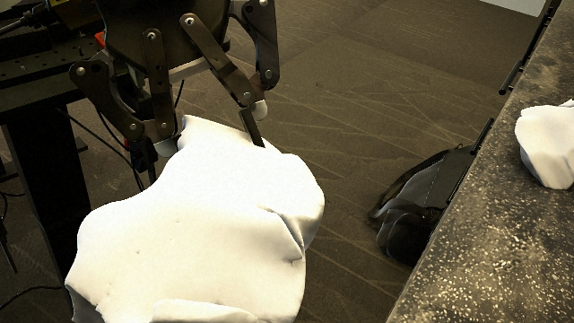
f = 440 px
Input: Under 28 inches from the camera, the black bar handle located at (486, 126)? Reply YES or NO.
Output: NO
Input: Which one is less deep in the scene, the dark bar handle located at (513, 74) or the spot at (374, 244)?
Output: The dark bar handle located at (513, 74) and the spot at (374, 244) differ in depth, and the closer of them is the dark bar handle located at (513, 74).
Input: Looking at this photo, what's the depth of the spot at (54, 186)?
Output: Measured from the camera, the spot at (54, 186) is 29.6 inches away.
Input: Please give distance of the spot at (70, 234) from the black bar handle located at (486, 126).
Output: The estimated distance from the black bar handle located at (486, 126) to the spot at (70, 234) is 34.0 inches.
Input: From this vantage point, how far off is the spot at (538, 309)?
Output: The spot at (538, 309) appears at a camera distance of 12.5 inches.
